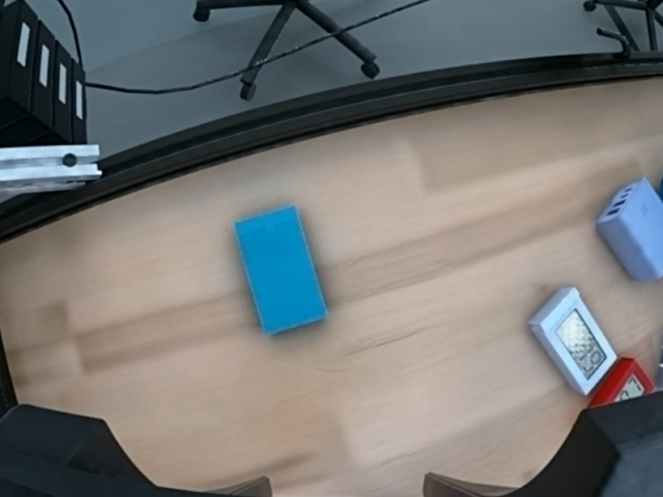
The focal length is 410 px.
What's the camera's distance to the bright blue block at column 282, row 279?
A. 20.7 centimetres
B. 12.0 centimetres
A
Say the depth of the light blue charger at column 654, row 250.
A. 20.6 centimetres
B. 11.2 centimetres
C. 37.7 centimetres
A
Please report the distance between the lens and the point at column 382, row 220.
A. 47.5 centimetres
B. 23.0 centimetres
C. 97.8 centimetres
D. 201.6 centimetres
B
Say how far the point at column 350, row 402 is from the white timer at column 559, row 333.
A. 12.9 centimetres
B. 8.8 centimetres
A
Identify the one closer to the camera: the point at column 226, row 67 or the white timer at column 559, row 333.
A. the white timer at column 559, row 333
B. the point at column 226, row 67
A
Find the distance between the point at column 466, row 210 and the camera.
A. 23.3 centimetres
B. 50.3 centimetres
A
